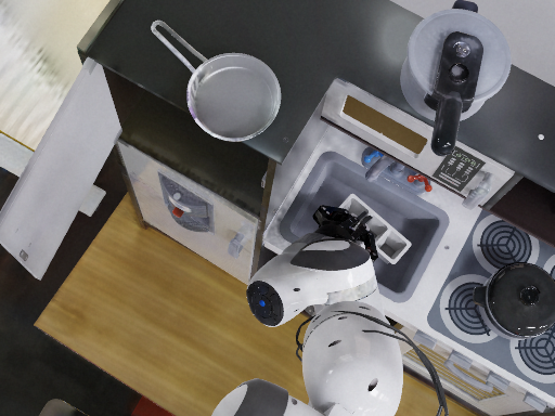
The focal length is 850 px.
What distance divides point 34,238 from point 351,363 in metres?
0.568

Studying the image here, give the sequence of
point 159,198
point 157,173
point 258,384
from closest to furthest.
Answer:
point 258,384 < point 157,173 < point 159,198

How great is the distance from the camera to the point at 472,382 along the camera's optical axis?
1.525 m

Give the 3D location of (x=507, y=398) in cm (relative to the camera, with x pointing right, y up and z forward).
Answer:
(43.5, -35.9, 160.6)

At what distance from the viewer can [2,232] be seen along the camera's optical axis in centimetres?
108.5

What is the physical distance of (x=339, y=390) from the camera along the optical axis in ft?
2.769

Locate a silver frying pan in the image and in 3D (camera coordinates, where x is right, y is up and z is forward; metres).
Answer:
(231, 88), at (-0.061, 0.159, 1.127)

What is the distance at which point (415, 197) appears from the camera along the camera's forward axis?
4.887 feet

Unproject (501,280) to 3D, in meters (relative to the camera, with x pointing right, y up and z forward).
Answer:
(0.363, -0.117, 1.380)

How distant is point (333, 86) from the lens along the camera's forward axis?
1.188m

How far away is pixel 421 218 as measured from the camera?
4.992 feet

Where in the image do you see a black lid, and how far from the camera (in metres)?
(521,287), 1.376 metres

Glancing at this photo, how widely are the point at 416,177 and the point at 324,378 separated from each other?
0.654 metres

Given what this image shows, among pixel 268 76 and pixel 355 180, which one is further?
pixel 355 180

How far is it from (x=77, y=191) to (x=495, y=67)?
65.2 centimetres

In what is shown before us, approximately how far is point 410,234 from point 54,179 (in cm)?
66.3

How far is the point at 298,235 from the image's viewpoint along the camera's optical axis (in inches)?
60.31

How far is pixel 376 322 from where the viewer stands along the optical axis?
906 millimetres

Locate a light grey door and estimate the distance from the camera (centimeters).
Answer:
(38, 229), 121.4 centimeters

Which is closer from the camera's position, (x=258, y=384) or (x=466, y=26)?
(x=258, y=384)
